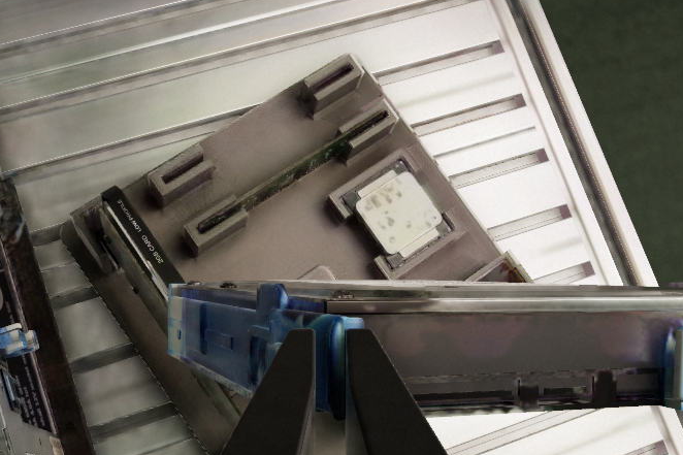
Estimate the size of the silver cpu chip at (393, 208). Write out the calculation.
Real size ≈ 5.2 cm
Opposite edges: (372, 179), (422, 249)
Size in the image = √((422 - 372)² + (249 - 179)²) = 86 px
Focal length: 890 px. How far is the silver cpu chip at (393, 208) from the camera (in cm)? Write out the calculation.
Distance = focal length × real size / size in the image = 890 × 5.2 / 86 = 53.8 cm
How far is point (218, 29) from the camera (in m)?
0.567
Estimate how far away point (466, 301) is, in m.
0.159
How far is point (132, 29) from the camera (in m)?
0.558
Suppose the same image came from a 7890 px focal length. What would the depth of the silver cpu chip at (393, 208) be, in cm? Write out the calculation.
Distance = focal length × real size / size in the image = 7890 × 5.2 / 86 = 477.1 cm
